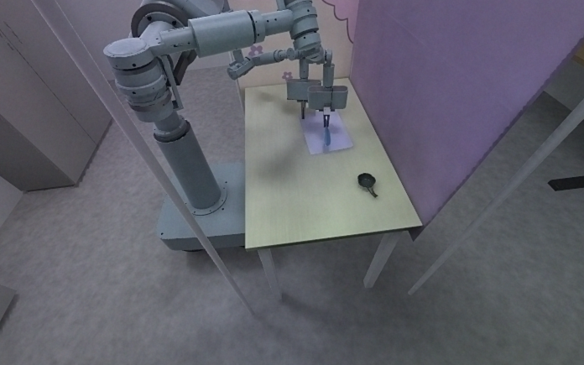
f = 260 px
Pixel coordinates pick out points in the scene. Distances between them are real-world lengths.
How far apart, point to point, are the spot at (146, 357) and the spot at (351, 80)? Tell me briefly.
Close to 1.8 meters.
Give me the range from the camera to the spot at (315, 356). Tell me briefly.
Maybe 1.3 meters.
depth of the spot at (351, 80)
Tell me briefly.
Approximately 1.4 meters.
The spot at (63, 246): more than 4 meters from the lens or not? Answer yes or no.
No
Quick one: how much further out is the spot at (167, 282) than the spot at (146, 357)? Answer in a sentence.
My estimate is 0.2 meters.
